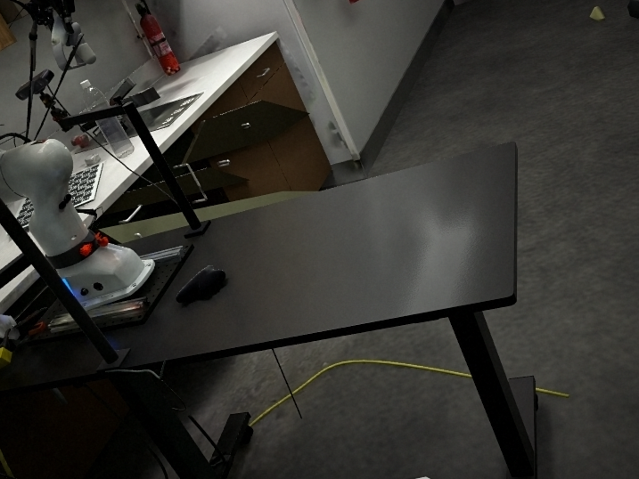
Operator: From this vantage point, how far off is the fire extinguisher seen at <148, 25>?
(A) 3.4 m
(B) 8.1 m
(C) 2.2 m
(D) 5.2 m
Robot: A
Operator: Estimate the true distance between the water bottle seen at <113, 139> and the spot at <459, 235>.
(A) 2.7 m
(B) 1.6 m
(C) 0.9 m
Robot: B
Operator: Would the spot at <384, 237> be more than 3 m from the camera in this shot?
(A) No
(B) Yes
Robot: A
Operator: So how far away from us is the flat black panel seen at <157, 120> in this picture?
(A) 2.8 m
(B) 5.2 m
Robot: A
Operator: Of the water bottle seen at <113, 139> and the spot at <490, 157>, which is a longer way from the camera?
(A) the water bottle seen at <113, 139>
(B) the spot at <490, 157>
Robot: A
